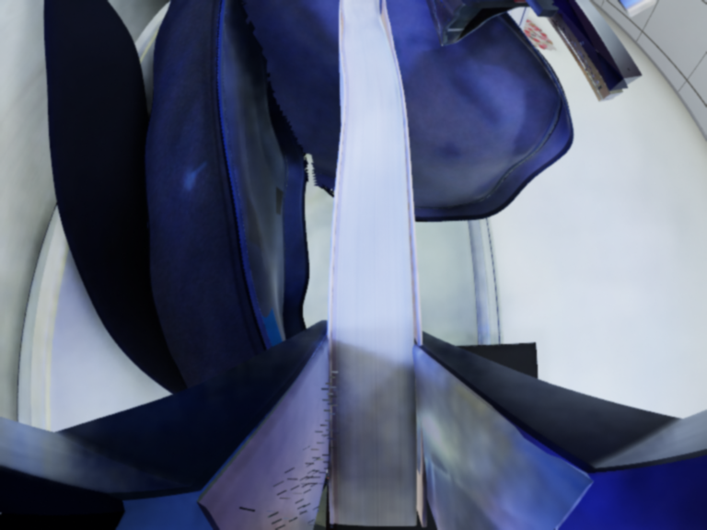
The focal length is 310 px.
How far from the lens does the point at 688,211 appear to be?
0.646m

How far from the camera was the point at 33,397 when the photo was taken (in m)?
0.074

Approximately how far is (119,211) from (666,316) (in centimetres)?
109.6

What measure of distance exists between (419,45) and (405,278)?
0.194 metres

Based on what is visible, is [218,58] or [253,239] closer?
[218,58]

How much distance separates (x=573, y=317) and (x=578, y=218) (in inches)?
10.62

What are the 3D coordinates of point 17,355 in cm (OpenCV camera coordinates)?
(-19.0, 5.1, 9.3)

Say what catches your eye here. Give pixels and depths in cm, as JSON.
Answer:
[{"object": "book", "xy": [373, 113], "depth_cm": 7.9}]

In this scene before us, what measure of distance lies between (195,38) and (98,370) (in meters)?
0.169

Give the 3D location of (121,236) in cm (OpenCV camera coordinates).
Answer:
(-11.3, -1.4, 12.1)

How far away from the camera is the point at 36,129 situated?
98mm

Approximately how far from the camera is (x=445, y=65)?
177 millimetres

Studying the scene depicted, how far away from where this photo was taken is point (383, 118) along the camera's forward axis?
78mm

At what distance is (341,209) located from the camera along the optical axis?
6.8 cm

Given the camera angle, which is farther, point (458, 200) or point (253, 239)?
point (458, 200)

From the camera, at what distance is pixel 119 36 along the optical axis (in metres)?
0.092

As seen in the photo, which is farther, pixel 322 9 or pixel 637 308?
pixel 637 308

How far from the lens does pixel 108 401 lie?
114 mm
